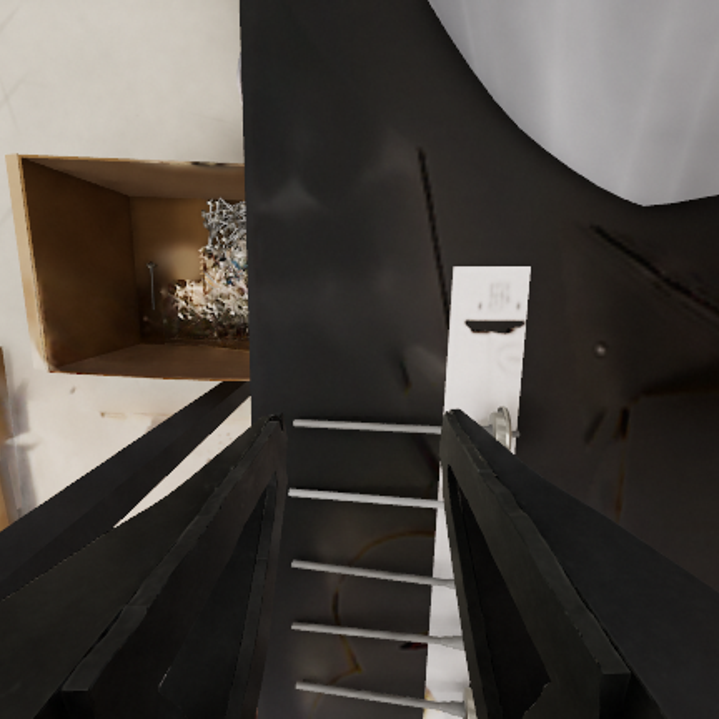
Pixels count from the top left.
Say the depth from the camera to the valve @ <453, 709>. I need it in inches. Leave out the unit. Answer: 10.6
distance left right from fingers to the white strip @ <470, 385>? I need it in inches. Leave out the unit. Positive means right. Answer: 2.6
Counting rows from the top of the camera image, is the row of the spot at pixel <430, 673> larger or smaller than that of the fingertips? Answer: larger
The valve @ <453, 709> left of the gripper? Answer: no
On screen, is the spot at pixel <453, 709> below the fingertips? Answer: yes
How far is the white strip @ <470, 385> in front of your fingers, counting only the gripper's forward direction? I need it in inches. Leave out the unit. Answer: 4.6
